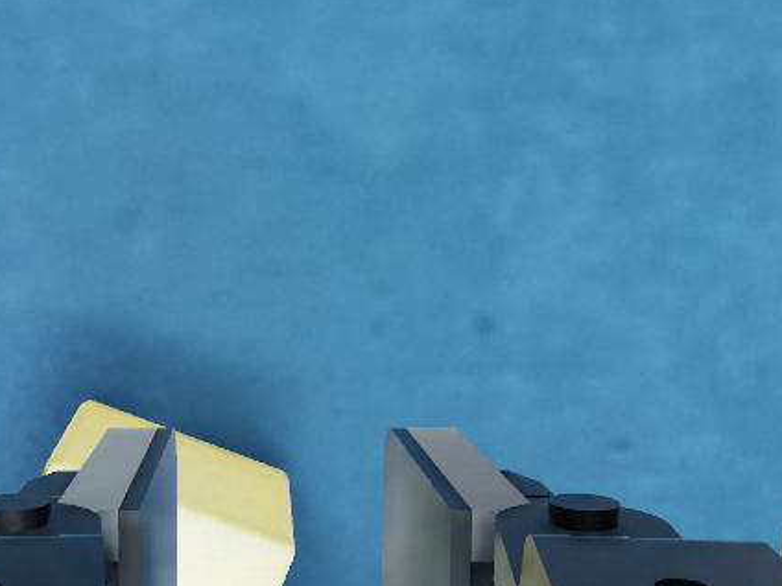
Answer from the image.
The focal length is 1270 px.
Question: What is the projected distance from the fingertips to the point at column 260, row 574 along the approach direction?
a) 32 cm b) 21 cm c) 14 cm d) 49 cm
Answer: b

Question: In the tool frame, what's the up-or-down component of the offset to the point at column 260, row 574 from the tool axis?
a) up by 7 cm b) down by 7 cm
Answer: b

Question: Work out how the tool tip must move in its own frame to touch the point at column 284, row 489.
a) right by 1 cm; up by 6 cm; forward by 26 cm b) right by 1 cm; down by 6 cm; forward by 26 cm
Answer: b

